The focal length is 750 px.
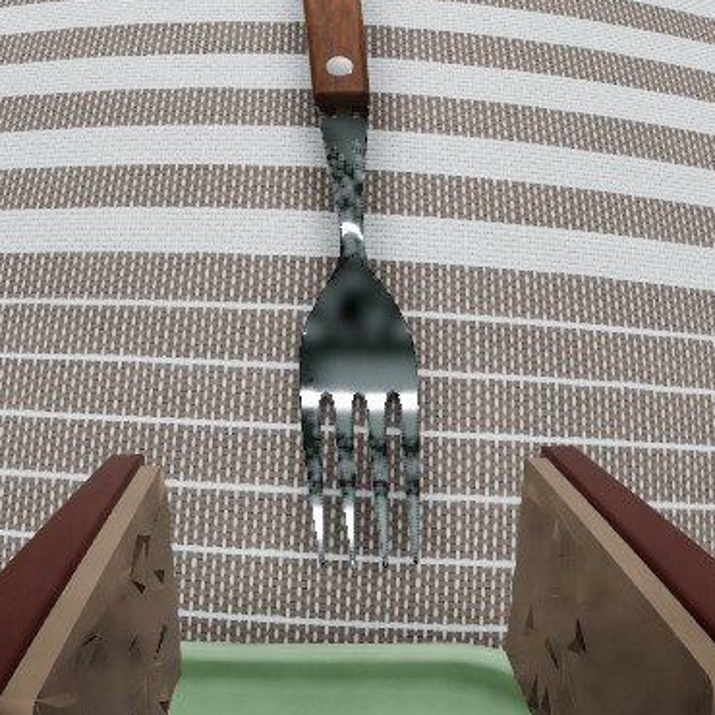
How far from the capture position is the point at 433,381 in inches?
6.06

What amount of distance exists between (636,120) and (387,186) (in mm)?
70

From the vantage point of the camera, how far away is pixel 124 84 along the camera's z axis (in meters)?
0.174

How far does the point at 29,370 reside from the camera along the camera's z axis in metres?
0.150

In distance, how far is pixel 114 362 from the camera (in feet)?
0.497

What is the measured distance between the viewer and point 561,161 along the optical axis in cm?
17.3

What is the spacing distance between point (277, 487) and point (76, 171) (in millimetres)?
89

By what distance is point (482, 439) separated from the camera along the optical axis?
15.1 cm

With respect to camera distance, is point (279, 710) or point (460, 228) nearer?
point (279, 710)

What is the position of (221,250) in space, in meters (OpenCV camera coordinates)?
(-0.029, -0.024, 0.161)

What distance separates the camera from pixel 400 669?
126 mm

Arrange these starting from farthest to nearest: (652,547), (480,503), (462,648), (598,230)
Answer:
1. (598,230)
2. (480,503)
3. (462,648)
4. (652,547)

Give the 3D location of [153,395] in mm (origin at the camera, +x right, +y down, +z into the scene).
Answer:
(-42, 7, 150)

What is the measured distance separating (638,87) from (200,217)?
0.388 feet

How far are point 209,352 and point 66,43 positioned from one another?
98 mm

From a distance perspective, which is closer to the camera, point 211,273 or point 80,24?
point 211,273

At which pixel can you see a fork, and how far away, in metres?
(354, 331), 0.151 metres

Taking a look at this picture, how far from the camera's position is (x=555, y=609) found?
58 mm
